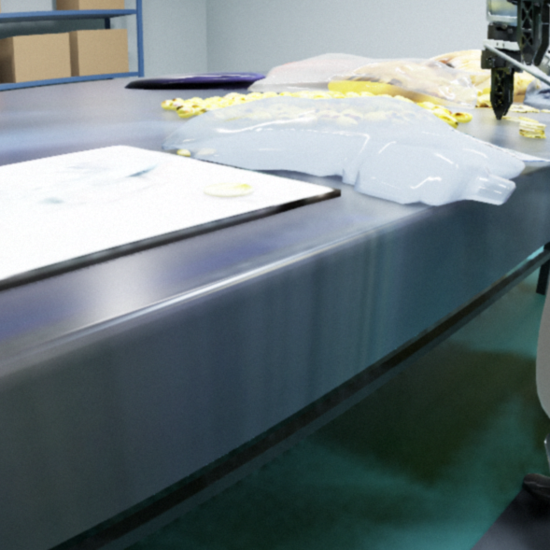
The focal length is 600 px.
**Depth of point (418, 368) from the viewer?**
~164.8 cm.

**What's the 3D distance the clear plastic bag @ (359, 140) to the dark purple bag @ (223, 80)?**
~94.7 cm.

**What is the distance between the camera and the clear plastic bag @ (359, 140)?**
~39.1 cm.

